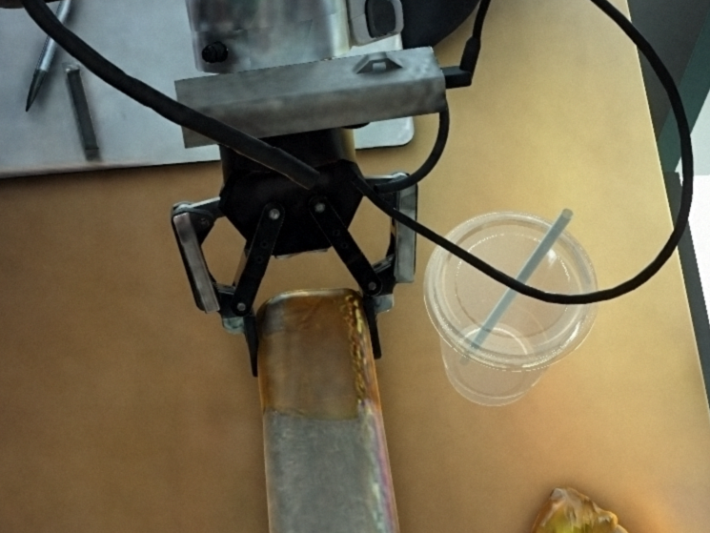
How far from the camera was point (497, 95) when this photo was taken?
100.5cm

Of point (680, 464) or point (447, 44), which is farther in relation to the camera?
point (447, 44)

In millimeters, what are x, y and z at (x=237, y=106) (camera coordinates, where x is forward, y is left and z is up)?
(749, 58, 79)

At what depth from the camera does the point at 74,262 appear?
94.2 cm

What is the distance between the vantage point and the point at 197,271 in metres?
0.85

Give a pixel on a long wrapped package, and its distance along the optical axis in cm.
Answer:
[317,432], 83.7 cm

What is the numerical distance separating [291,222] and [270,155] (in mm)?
143

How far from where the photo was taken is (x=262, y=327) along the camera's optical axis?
2.864ft

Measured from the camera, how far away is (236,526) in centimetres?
87.1

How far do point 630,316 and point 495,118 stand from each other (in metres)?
0.16

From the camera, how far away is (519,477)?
889mm

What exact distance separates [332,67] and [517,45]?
0.916 feet

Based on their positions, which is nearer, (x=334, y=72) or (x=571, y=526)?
(x=334, y=72)

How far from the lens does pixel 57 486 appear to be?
87.8cm

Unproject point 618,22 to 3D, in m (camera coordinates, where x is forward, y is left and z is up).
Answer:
(0.631, -0.109, 0.101)

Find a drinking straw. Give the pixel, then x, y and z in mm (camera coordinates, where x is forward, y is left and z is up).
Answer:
[530, 263], at (796, -92, 1)

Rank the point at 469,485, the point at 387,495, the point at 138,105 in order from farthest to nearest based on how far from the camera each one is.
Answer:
the point at 138,105
the point at 469,485
the point at 387,495

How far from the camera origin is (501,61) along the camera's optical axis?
1017mm

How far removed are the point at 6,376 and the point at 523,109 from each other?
1.221 ft
